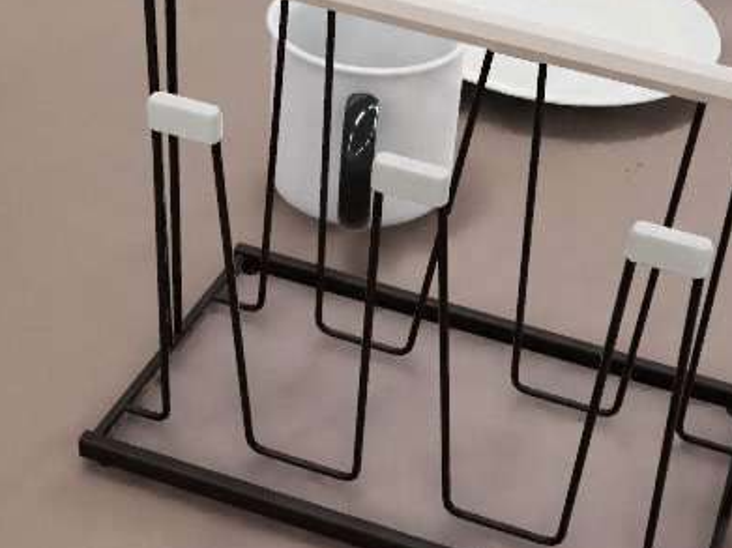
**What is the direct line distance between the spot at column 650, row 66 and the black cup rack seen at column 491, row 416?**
Around 18.0 centimeters

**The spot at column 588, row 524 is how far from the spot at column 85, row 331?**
Around 21.8 centimeters

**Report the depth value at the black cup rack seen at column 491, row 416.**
Around 53.3 centimeters

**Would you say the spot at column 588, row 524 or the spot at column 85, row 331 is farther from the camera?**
The spot at column 85, row 331

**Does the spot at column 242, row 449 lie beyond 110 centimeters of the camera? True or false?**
False

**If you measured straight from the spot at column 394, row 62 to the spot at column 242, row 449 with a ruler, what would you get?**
Around 23.7 centimeters

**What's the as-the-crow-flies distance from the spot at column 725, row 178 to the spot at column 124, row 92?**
Around 31.0 centimeters

